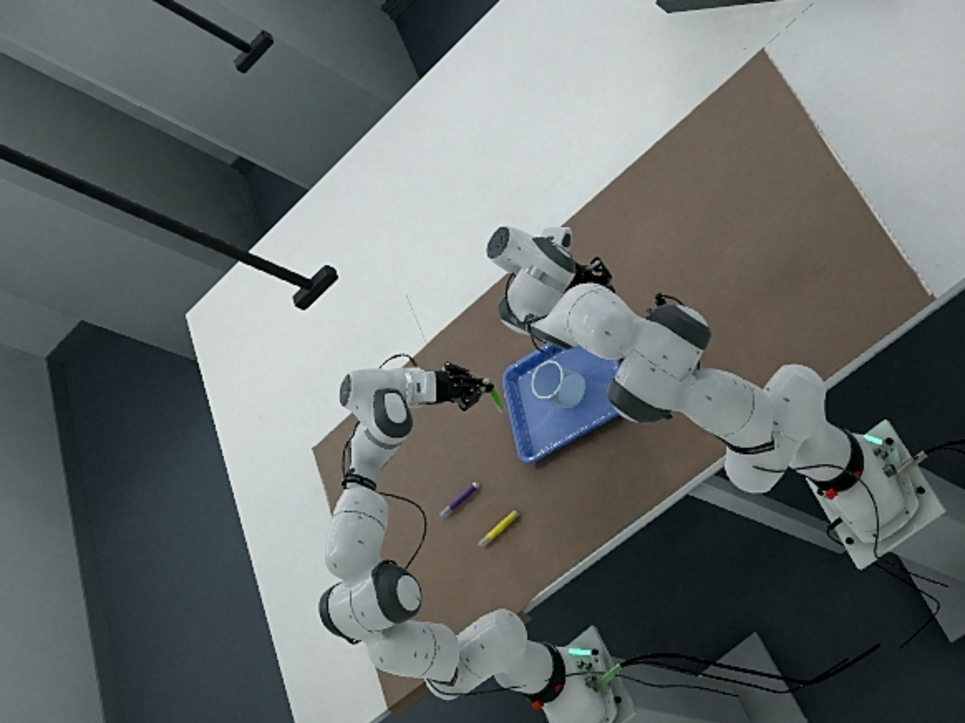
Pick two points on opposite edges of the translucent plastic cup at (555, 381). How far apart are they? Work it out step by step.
True size ~ 12.5 cm
Edges: (534, 374), (585, 393)
Size in pixels = sqrt((585 - 534)**2 + (393 - 374)**2) = 54 px
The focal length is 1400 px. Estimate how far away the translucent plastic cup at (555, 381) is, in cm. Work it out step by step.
Distance from the camera = focal length * true size / size in pixels = 1400 * 12.5 / 54 = 324.1 cm
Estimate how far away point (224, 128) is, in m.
4.644
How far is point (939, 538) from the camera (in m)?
2.934
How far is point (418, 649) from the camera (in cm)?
273.3
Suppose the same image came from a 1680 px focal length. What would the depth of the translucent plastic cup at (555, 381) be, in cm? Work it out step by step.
Distance from the camera = focal length * true size / size in pixels = 1680 * 12.5 / 54 = 388.9 cm
